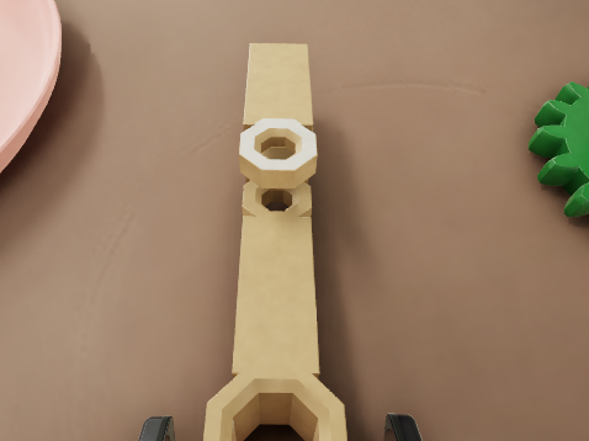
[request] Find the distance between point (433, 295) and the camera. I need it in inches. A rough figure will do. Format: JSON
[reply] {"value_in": 7}
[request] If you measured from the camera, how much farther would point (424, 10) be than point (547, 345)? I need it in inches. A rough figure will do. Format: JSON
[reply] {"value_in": 4}
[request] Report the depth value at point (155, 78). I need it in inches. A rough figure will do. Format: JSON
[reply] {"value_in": 8}
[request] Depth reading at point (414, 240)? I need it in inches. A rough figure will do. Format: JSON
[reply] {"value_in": 7}
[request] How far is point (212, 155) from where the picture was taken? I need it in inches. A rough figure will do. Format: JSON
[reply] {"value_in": 8}
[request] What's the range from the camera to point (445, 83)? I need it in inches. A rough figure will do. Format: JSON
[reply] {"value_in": 9}
